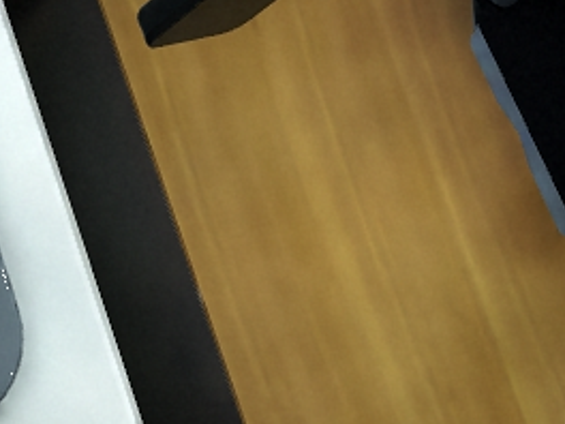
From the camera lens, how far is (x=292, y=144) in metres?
0.931

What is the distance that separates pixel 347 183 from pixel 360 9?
0.108 meters

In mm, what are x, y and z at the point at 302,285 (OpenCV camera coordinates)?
(12, 44, 919)

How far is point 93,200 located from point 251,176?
11.6 cm

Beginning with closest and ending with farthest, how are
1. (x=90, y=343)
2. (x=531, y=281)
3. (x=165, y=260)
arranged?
1. (x=90, y=343)
2. (x=165, y=260)
3. (x=531, y=281)

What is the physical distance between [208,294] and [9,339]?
21.07 inches

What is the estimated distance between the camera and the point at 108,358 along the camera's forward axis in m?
0.388

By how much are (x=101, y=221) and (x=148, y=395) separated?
9.9 centimetres

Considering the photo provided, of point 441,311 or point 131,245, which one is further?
point 441,311

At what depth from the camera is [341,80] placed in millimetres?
935

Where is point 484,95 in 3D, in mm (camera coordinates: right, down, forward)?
(122, -70, 928)

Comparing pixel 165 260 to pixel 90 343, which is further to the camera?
pixel 165 260

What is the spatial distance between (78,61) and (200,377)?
191 millimetres

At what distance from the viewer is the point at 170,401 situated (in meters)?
0.836

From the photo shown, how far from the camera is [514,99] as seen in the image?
0.668ft

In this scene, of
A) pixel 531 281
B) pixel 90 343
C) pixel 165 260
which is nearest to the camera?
pixel 90 343

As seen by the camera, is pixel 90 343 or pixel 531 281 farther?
pixel 531 281

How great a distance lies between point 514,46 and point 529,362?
2.366 ft

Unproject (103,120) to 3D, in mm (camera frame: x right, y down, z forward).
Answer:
(-100, -51, 861)

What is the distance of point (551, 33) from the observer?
0.196 metres

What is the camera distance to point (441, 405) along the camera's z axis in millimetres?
904

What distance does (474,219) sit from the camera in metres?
0.918

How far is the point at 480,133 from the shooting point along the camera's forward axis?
3.035 feet
